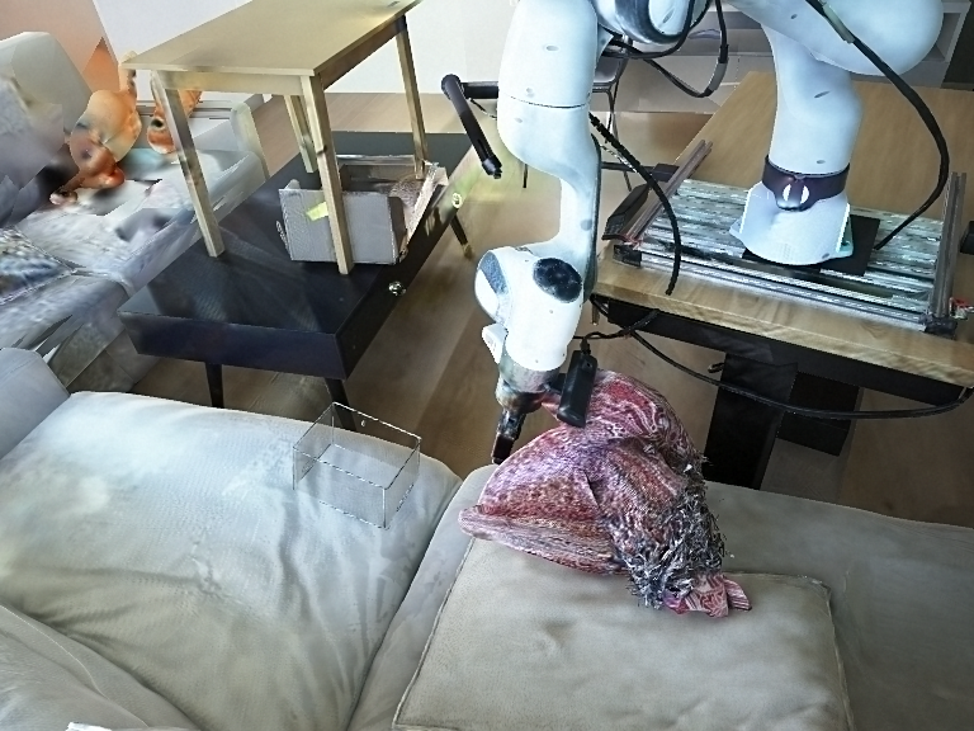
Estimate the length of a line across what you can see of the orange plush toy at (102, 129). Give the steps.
Physical size: about 22.8 cm
Edges: (77, 121), (135, 140)
Size in the image = sqrt((135 - 77)^2 + (140 - 121)^2) = 61 px
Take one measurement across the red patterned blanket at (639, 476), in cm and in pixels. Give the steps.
Physical size: about 27.4 cm
Edges: (599, 574), (670, 404)
Size in the image = sqrt((670 - 599)^2 + (574 - 404)^2) = 184 px
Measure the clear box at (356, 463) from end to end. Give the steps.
Physical size: about 22.7 cm
Edges: (298, 440), (412, 487)
Size in the image = sqrt((412 - 298)^2 + (487 - 440)^2) = 123 px
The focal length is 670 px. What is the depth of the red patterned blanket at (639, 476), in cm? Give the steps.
Depth = focal length * physical size / size in the image = 670 * 27.4 / 184 = 99.8 cm
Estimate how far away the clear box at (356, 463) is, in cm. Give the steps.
Depth = focal length * physical size / size in the image = 670 * 22.7 / 123 = 123.7 cm
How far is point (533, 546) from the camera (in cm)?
100.2
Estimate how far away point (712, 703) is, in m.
0.786
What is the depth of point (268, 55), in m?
1.497
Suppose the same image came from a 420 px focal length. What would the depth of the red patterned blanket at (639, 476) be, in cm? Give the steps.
Depth = focal length * physical size / size in the image = 420 * 27.4 / 184 = 62.5 cm
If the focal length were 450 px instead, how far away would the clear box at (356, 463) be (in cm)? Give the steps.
Depth = focal length * physical size / size in the image = 450 * 22.7 / 123 = 83.0 cm
